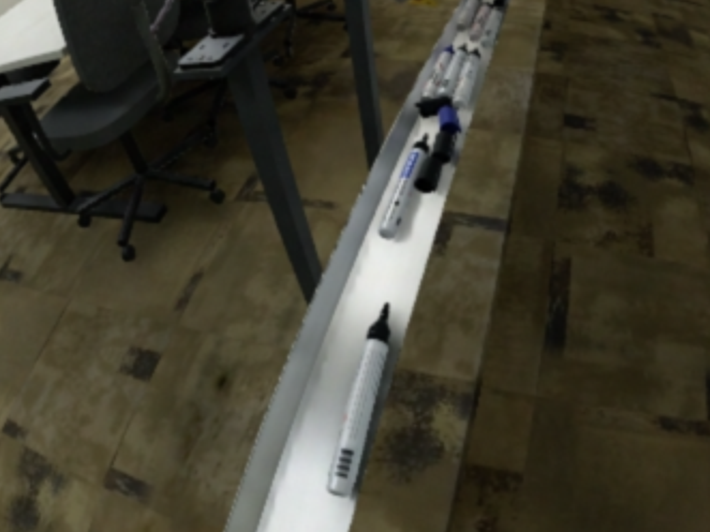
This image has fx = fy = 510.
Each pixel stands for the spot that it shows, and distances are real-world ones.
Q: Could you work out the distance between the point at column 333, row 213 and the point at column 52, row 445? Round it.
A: Best guess: 112cm.
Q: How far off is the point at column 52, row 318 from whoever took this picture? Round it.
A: Estimated at 155cm.
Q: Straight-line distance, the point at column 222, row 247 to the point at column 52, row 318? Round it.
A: Around 67cm, point to point.
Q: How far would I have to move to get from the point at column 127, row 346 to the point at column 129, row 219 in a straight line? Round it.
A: I'd say 45cm.
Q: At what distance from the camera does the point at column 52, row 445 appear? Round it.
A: Approximately 124cm.
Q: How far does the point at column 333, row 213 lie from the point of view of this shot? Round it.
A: Around 161cm.
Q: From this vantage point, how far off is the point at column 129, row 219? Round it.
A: Depth: 163cm.
